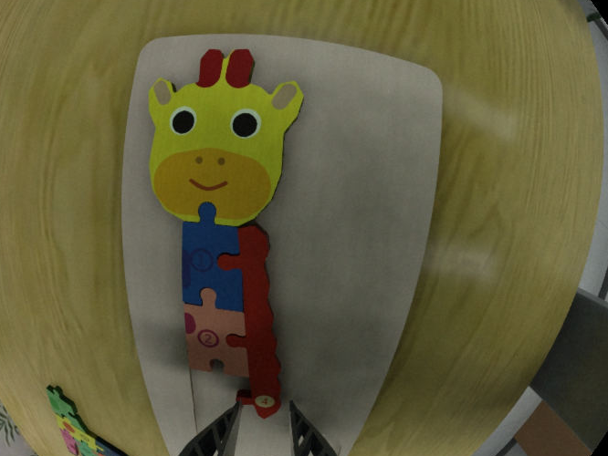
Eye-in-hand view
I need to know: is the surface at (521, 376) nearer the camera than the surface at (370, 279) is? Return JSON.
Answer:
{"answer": false}
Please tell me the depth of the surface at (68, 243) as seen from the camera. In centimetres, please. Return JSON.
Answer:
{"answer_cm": 10.1}
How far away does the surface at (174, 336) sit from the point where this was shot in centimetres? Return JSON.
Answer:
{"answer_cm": 10.9}
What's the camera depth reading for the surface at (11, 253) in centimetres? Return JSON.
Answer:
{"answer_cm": 9.8}
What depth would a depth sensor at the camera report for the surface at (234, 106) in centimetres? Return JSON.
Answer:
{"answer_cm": 8.9}
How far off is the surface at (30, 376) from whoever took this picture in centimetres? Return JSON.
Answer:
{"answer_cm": 11.8}
